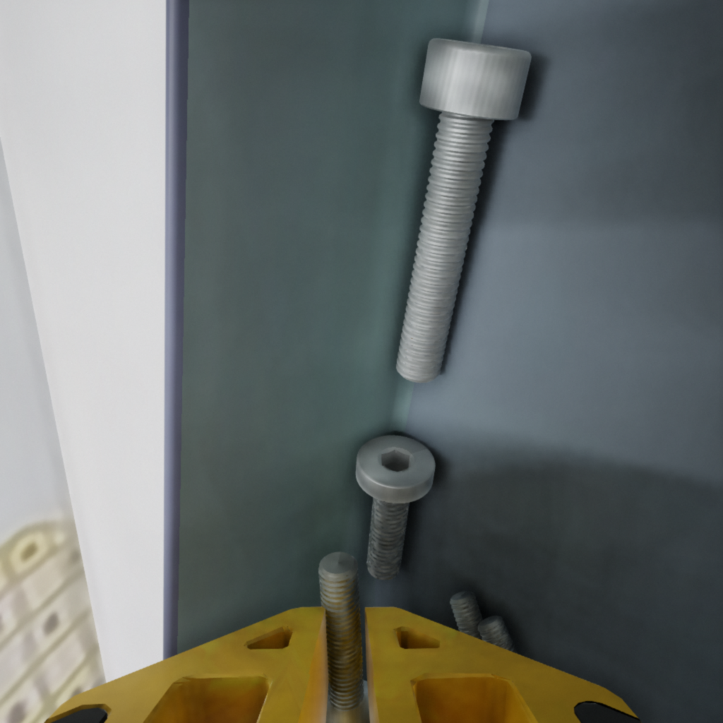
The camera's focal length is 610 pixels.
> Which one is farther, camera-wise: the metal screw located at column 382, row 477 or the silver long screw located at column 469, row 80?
metal screw
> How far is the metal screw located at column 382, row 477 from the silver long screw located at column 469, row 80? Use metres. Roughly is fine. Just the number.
0.06
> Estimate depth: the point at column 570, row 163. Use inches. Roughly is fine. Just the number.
3
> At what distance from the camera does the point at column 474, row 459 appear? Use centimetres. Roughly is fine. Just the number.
10
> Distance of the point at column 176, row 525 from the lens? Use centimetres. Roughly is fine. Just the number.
8
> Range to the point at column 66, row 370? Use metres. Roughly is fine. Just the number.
0.20
